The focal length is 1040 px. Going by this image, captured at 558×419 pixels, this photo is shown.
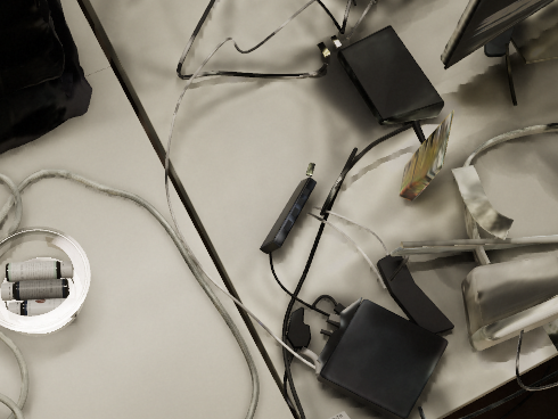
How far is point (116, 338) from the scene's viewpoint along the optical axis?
125.9 centimetres

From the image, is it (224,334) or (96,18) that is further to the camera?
(96,18)

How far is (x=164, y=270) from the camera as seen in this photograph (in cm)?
129.4

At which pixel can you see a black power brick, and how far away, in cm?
(387, 89), 138.2 cm

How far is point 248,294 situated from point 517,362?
33.9 centimetres

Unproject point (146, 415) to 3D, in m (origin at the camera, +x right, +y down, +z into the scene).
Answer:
(-0.158, 0.245, 1.232)

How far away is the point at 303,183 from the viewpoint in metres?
1.311

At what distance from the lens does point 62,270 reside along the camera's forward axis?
1.256 m

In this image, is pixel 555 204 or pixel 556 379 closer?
pixel 555 204

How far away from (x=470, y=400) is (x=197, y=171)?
1.481ft

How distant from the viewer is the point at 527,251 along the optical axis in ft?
4.437

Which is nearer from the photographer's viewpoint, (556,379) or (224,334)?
(224,334)

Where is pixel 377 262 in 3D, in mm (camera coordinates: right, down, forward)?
(125, 67, 1317)

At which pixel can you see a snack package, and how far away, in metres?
(418,165), 1.295 metres

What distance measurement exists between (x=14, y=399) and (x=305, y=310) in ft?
1.201

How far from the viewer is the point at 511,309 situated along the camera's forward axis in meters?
1.245

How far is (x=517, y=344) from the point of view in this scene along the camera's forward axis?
130.8 cm

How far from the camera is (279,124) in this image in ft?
4.519

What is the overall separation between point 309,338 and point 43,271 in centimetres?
33.2
